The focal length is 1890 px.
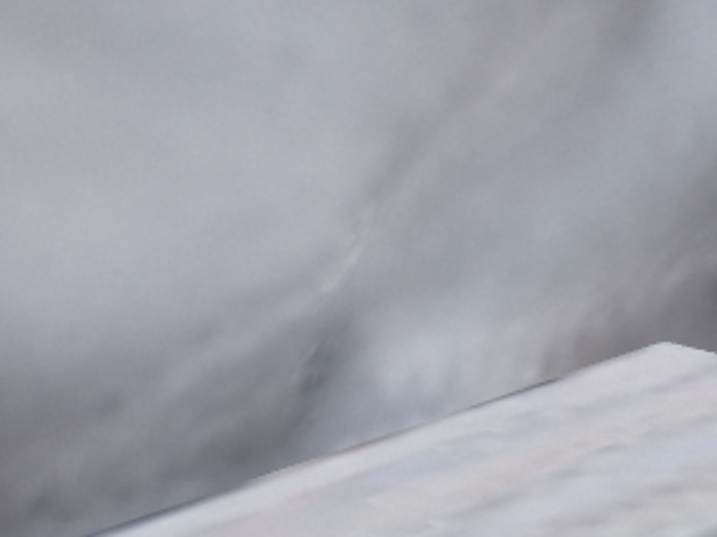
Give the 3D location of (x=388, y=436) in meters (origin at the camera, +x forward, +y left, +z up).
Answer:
(0.313, -0.005, -0.028)

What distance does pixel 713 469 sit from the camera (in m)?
0.289

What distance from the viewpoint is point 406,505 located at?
0.928 feet

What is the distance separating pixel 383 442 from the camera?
310 millimetres

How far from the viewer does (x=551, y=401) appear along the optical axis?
32.5 centimetres

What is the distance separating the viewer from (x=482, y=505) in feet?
0.921

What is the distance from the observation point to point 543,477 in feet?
0.953

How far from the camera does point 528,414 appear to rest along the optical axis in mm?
319

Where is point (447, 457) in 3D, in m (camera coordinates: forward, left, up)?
(0.302, -0.014, -0.030)

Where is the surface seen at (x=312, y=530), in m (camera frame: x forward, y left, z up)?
(0.275, 0.007, -0.038)

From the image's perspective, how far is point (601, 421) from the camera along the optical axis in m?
0.313

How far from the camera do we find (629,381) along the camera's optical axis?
0.332m
